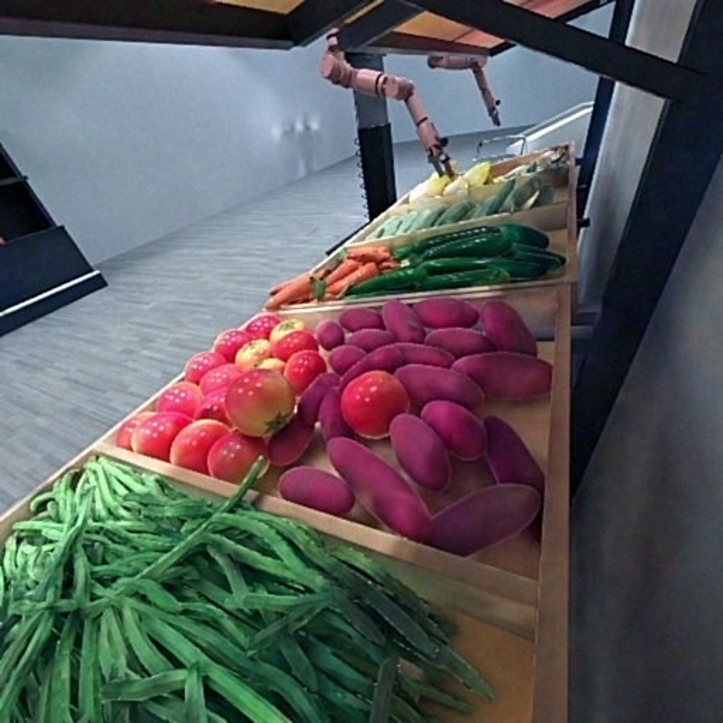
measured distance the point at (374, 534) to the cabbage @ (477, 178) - 47.3 inches
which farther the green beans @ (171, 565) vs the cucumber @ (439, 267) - The cucumber
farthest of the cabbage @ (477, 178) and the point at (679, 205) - The cabbage @ (477, 178)
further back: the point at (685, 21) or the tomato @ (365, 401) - The point at (685, 21)
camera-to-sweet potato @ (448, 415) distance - 12.9 inches
